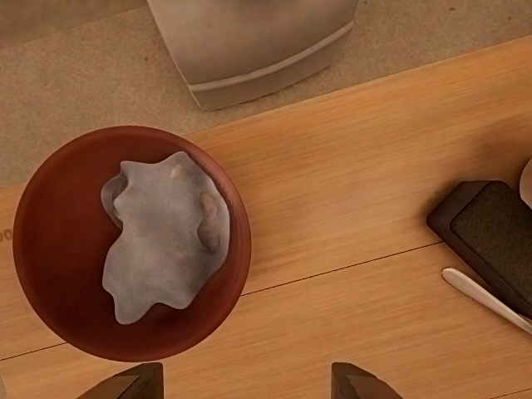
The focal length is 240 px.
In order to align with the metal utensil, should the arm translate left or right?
Right.
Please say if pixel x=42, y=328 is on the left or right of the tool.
Left.
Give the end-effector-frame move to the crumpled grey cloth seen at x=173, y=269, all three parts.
4.7 cm left / 2.1 cm up / 5.5 cm forward.
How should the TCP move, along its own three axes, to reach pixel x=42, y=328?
18.7 cm left / 5.4 cm down / 11.8 cm forward.
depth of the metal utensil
19.7 cm.
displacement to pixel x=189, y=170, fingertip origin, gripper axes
4.0 cm left / 7.9 cm up / 6.6 cm forward.
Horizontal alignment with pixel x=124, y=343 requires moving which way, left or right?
Left.
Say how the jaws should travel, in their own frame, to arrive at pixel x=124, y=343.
8.2 cm left / 2.9 cm down / 6.3 cm forward.
